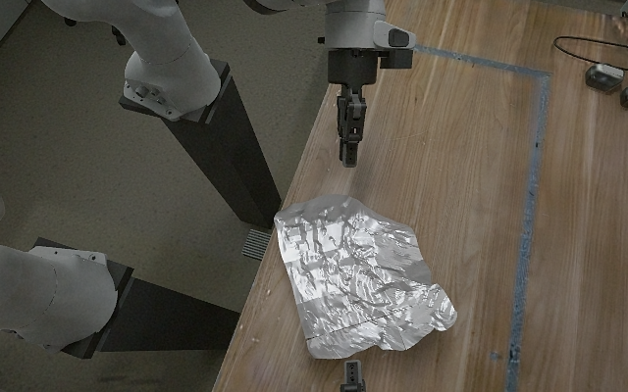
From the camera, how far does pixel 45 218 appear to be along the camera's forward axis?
1719mm

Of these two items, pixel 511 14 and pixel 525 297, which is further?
pixel 511 14

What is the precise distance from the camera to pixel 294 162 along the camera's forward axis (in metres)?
1.744

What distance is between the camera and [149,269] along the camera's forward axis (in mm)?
1598

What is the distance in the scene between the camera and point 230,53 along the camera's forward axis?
2008 mm

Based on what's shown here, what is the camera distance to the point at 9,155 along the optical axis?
1857 mm

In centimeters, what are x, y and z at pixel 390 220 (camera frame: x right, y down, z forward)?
(13.8, 4.5, 68.4)

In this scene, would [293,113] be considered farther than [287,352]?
Yes

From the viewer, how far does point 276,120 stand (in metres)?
1.835

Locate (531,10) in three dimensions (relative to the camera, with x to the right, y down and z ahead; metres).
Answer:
(0.525, -0.449, 0.915)

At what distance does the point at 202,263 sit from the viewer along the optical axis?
5.232 feet

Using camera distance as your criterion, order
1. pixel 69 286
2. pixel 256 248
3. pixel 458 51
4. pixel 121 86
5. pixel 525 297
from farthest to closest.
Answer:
pixel 121 86 → pixel 256 248 → pixel 458 51 → pixel 525 297 → pixel 69 286

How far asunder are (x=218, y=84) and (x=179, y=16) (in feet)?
0.627

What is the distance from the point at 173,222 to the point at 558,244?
144.8 cm

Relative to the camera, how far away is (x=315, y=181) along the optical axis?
2.568 ft

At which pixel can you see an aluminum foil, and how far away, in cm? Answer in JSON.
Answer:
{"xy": [373, 277], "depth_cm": 64.2}

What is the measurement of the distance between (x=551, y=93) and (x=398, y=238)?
1.661 feet

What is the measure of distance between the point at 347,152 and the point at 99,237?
149.5 centimetres
